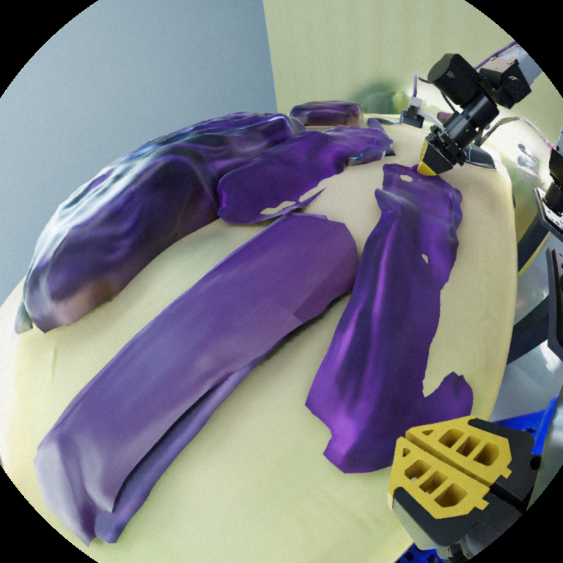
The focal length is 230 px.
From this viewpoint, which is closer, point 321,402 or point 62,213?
point 321,402

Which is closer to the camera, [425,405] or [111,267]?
[425,405]

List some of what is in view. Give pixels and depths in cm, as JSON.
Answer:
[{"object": "purple cloth strip", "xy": [381, 363], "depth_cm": 15.5}]

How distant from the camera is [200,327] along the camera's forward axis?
0.636 ft

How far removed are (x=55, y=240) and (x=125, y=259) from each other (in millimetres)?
117

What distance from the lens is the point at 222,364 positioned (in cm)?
17.1

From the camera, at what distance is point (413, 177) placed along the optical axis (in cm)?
34.1

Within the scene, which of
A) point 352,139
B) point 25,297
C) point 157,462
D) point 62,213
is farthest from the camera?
point 352,139

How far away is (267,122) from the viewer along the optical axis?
0.35 metres

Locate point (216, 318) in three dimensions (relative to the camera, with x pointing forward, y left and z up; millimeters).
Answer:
(198, 57, -33)

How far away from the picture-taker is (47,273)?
0.19 meters

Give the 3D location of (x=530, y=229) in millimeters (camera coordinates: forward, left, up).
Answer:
(327, -627, 130)

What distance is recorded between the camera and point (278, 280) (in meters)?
0.22

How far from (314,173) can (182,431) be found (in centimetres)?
37.7

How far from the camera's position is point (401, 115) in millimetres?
283

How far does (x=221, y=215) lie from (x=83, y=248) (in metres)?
0.19

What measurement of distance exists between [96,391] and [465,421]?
286mm

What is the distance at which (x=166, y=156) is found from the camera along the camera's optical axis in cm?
24.3
